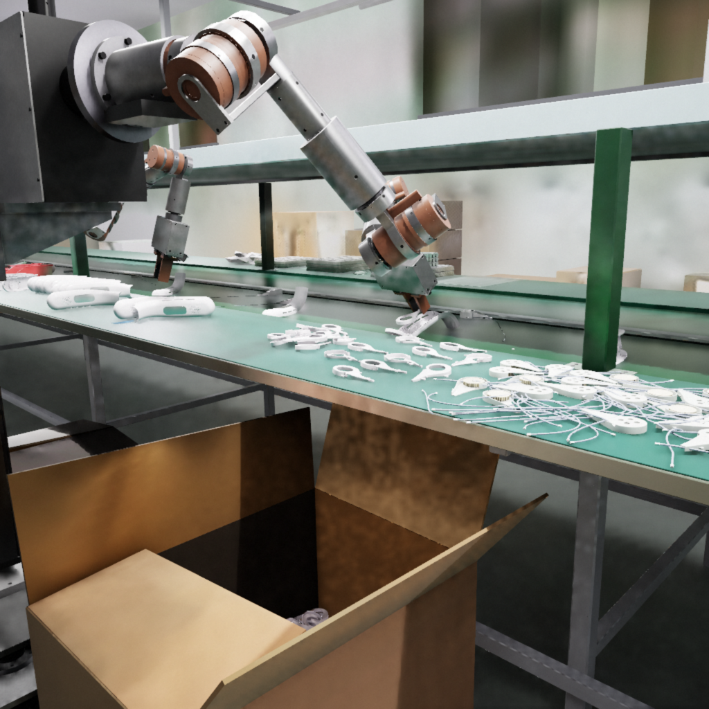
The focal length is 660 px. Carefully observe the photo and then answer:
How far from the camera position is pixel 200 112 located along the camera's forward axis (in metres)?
0.873

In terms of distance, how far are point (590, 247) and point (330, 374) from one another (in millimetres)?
481

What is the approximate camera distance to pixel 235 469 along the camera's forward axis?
1.230 metres

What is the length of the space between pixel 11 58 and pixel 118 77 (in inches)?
8.27

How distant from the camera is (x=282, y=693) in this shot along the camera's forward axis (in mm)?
820

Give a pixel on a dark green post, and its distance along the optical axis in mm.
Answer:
(604, 229), 1062 mm

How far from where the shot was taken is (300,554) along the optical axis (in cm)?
137.5

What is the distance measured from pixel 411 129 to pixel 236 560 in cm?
91.9

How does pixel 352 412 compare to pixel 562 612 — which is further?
pixel 562 612

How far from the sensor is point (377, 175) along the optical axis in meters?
1.005

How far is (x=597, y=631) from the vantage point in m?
1.249

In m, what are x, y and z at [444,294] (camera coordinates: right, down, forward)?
(0.312, -0.207, 2.276)

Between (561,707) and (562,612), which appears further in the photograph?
(562,612)

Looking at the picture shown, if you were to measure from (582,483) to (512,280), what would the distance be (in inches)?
58.50

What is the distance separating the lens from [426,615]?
1.011 meters

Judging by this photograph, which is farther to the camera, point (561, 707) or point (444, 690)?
point (561, 707)

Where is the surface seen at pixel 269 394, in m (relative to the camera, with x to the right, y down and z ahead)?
(-0.415, 0.195, 3.226)

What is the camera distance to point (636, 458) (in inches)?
29.27

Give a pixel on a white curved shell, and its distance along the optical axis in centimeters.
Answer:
[91,298], 196.4 centimeters
